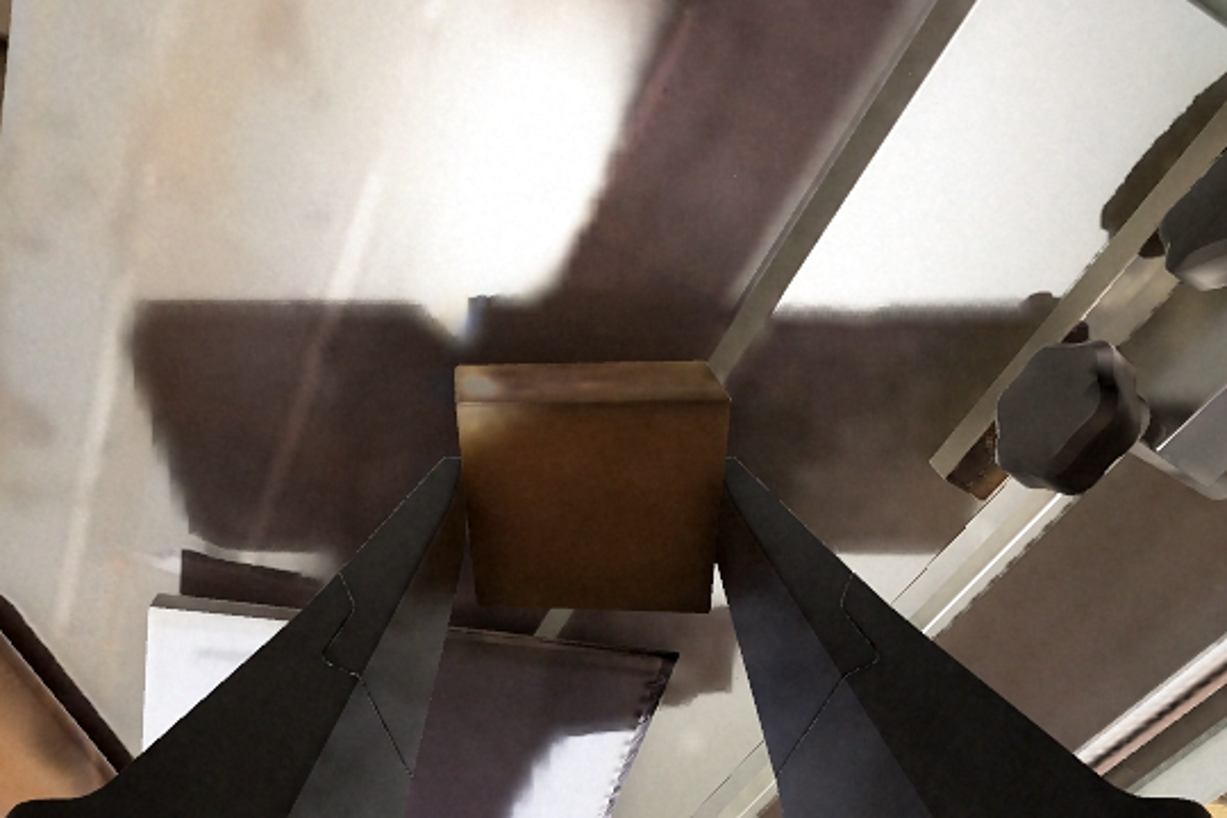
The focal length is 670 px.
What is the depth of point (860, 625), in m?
0.09
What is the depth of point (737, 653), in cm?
19.3
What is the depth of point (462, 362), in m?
0.15
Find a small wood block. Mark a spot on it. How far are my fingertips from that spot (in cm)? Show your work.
Where the fingertips would meet: pixel (600, 467), depth ≈ 13.0 cm
Small wood block: pixel (603, 453), depth ≈ 11.6 cm
Forward = object depth - fingertip depth = 11.6 - 13.0 = -1.4 cm
Right of the fingertips ≈ 0.0 cm
Down from the fingertips ≈ -0.4 cm
Total distance = sqrt(forward^2 + right^2 + down^2) = sqrt((-1.4)^2 + 0.0^2 + (-0.4)^2) = 1.5 cm
